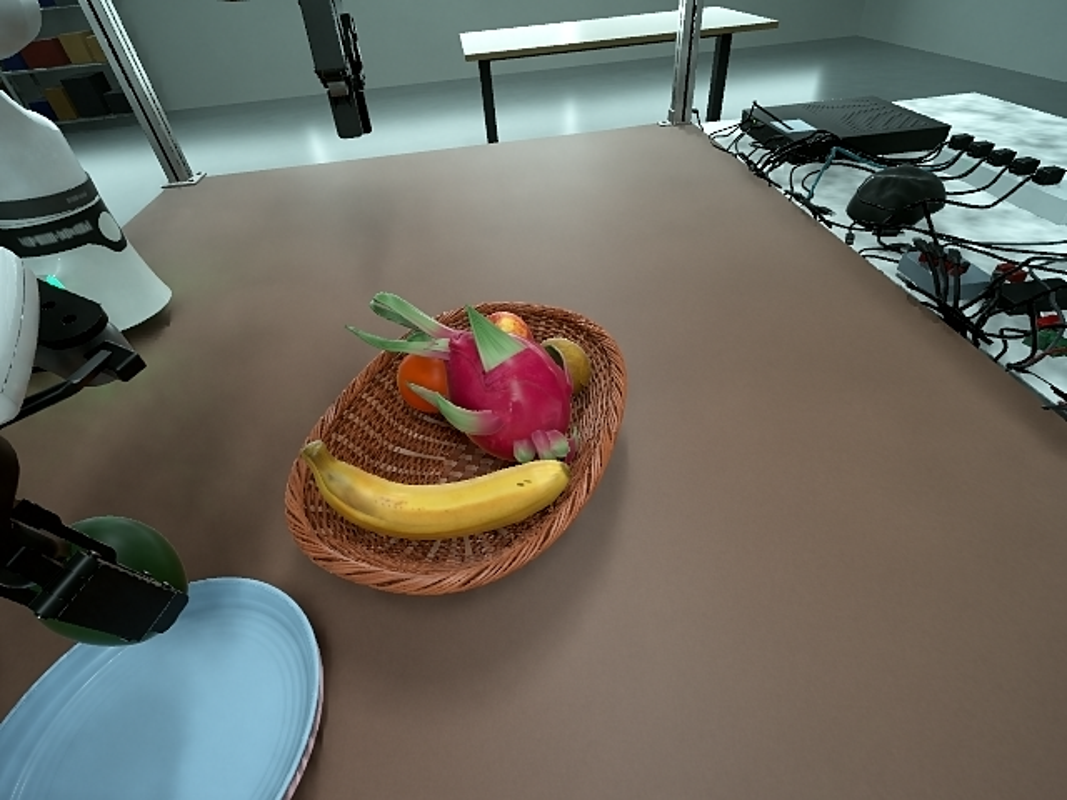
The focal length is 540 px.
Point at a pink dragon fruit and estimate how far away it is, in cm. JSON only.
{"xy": [527, 389], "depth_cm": 42.0}
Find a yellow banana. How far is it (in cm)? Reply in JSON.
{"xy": [382, 504], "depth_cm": 40.3}
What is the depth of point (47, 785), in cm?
31.9
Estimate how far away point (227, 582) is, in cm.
38.4
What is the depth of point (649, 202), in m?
0.940
